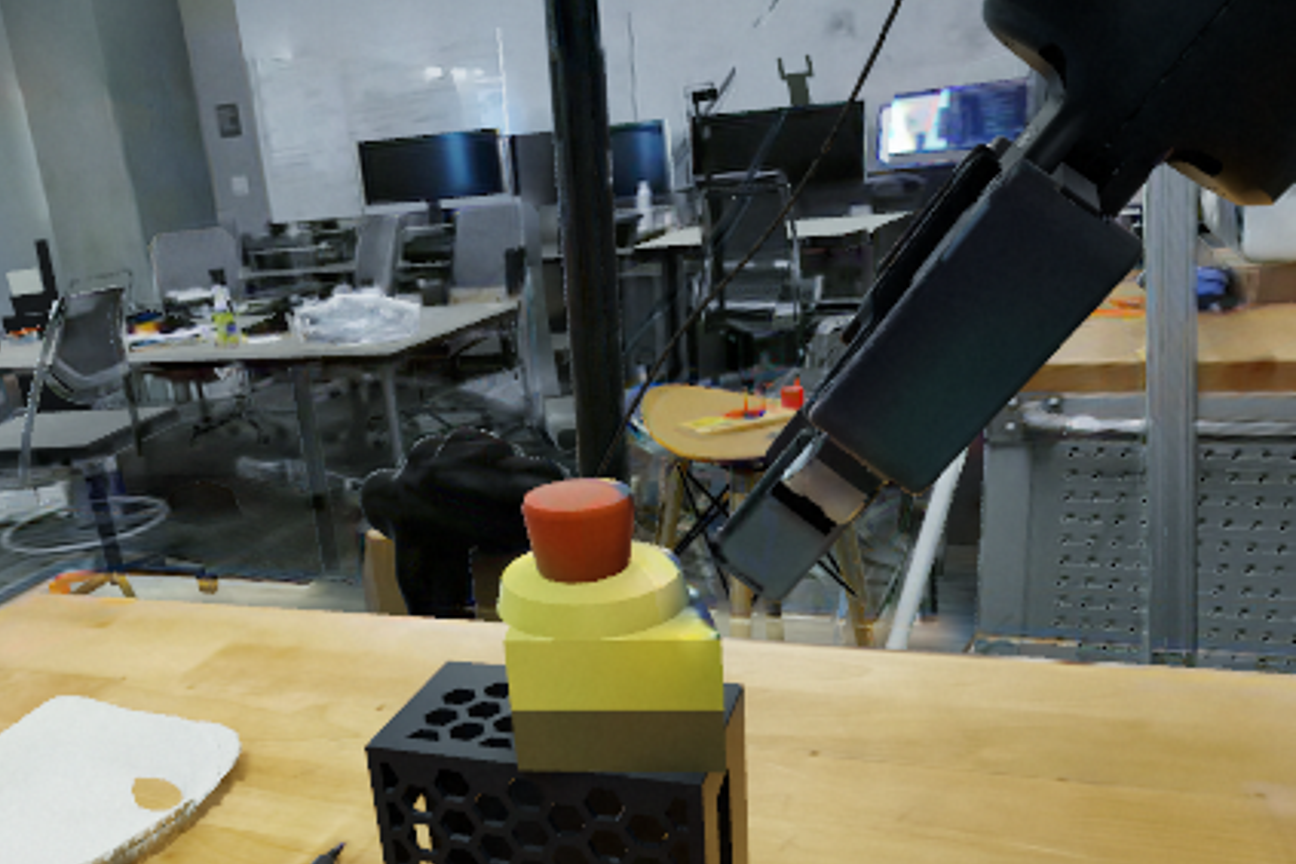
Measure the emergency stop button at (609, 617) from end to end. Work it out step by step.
Actual size ≈ 10.5 cm
Endpoints: (604, 478), (615, 771)
Apparent size = √((615 - 604)² + (771 - 478)²) = 293 px
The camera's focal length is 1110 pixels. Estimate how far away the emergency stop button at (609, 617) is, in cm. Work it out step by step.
Distance = focal length · actual size / apparent size = 1110 · 10.5 / 293 = 39.8 cm
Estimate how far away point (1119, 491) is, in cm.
121.3
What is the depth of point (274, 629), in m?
0.913
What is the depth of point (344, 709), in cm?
76.5
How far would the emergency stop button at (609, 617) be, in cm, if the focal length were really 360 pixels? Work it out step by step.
Distance = focal length · actual size / apparent size = 360 · 10.5 / 293 = 12.9 cm
